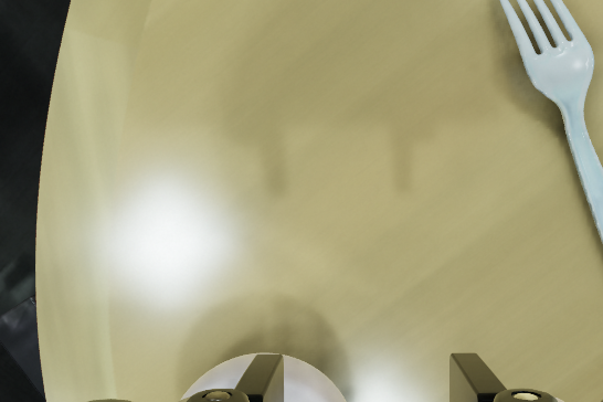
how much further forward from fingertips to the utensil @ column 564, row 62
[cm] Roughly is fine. 6 centimeters
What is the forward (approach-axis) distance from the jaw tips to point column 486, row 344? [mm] 95 millimeters
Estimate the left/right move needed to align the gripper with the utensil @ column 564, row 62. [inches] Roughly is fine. right 3 inches
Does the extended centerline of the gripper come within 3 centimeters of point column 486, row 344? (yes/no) no
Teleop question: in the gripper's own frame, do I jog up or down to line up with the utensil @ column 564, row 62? up
